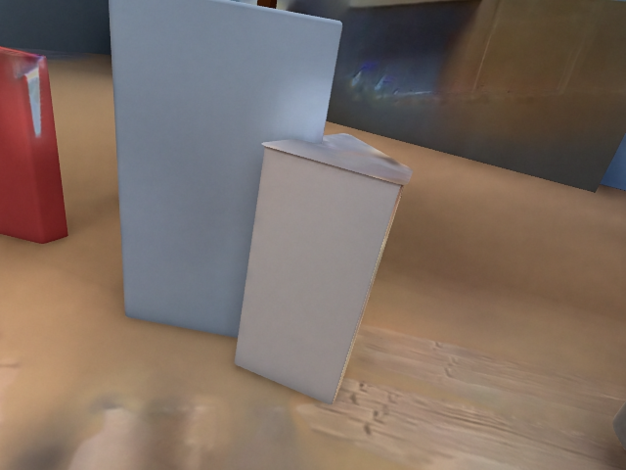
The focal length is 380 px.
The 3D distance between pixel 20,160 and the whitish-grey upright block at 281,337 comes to 505mm.
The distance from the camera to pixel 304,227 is 378mm.
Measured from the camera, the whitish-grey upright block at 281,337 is 439mm away.
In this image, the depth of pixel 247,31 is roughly 370mm.
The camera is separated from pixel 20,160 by 594mm.
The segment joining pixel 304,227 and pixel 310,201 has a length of 29mm.
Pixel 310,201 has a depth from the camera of 366mm.
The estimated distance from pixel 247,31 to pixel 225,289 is 300mm.
